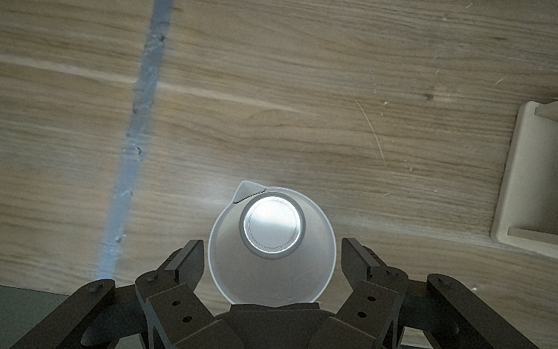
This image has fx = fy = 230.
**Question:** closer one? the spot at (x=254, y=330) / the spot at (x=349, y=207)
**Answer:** the spot at (x=254, y=330)

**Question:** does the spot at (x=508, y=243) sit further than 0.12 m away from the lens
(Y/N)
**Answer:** Y

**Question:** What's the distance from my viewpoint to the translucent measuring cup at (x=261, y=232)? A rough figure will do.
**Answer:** approx. 0.23 m

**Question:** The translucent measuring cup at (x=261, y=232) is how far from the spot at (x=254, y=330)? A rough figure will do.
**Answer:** approx. 0.16 m

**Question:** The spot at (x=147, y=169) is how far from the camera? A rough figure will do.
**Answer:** approx. 0.23 m

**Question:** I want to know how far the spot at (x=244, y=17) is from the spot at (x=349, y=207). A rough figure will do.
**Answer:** approx. 0.23 m

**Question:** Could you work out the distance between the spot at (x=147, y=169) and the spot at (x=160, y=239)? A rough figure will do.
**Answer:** approx. 0.07 m

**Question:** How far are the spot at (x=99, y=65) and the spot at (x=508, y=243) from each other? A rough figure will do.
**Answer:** approx. 0.45 m

